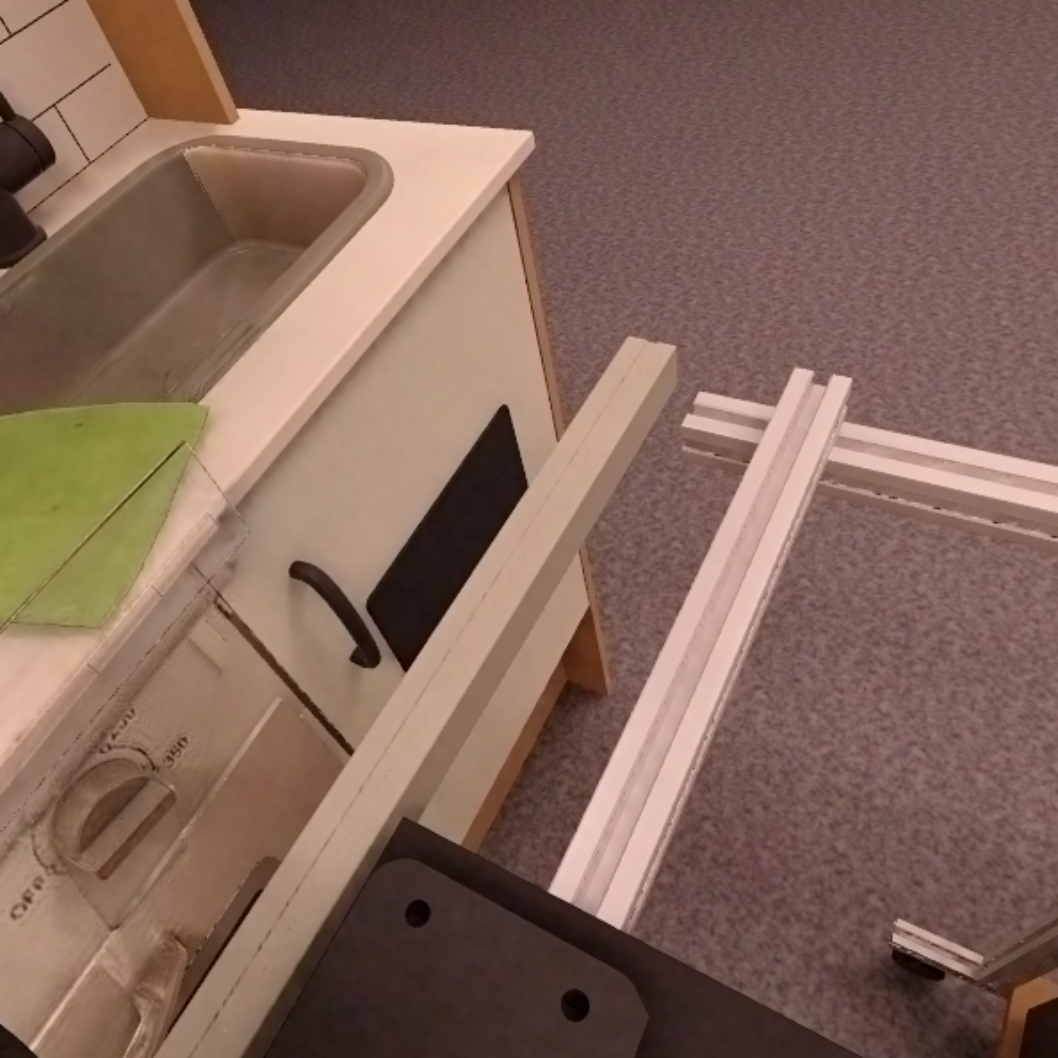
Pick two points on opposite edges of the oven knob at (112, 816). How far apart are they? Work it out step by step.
Actual span ≈ 3.3 cm
Edges: (73, 781), (140, 841)
Span in the image = √((140 - 73)² + (841 - 781)²) = 90 px
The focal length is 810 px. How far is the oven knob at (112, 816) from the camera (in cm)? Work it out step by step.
Depth = focal length × actual span / span in the image = 810 × 3.3 / 90 = 29.7 cm
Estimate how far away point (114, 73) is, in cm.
50.3
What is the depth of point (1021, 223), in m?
1.247
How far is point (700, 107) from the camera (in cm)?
163.0
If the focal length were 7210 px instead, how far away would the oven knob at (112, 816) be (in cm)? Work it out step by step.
Depth = focal length × actual span / span in the image = 7210 × 3.3 / 90 = 264.4 cm
